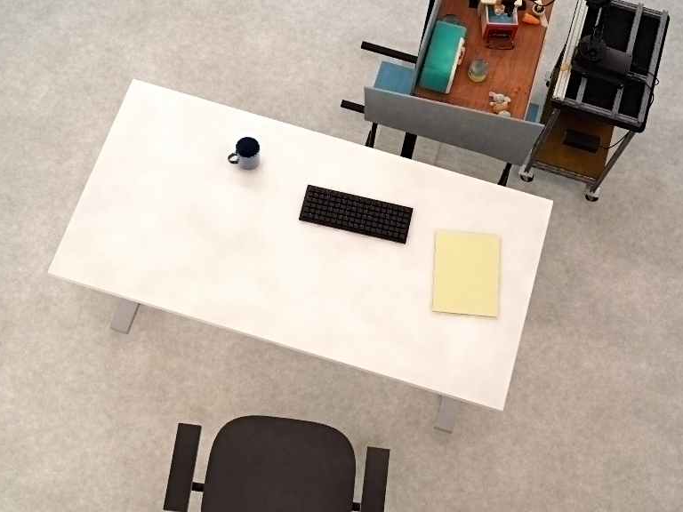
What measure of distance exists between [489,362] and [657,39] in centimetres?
142.4

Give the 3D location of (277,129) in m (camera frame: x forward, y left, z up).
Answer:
(3.323, 0.217, 0.432)

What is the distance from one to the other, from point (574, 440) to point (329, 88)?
178.3 cm

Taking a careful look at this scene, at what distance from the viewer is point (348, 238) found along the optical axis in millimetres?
3191

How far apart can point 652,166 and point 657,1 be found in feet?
2.809

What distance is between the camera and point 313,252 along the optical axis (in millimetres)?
3167

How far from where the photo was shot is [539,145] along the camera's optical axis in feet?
12.520

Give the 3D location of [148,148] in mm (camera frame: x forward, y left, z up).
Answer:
(3274, 646, 363)

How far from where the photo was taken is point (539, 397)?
376.8 centimetres

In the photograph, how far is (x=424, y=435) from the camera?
12.120 ft

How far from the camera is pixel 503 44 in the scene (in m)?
3.570

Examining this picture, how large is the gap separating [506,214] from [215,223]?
96.4cm

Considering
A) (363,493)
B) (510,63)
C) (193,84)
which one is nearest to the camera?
(363,493)

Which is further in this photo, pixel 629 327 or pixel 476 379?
pixel 629 327

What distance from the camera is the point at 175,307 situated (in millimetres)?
3078

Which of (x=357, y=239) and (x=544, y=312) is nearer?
(x=357, y=239)

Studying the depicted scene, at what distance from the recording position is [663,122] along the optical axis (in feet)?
13.905
